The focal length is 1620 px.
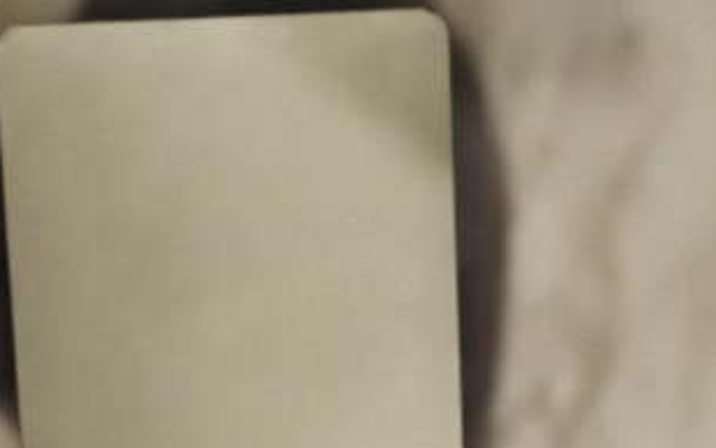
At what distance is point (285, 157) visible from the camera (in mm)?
143

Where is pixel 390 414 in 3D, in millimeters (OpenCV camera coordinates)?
(3, 17, 147)

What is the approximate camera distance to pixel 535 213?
149 millimetres

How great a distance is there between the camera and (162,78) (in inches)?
5.58

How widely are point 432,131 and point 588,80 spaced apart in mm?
16

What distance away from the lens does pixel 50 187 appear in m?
0.143

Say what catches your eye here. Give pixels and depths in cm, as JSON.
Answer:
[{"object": "flat rectangular sheet", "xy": [155, 269], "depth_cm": 14.4}]

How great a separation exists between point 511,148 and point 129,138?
0.035 metres

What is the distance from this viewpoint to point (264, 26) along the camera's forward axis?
0.464 ft

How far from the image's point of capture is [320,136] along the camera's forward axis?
0.143 m

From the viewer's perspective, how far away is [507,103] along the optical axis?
0.488 ft

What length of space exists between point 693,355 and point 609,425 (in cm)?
1.0

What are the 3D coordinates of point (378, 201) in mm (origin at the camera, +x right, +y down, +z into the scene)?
(2, -2, 144)

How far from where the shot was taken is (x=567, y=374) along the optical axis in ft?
0.492

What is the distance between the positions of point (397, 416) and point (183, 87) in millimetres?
35
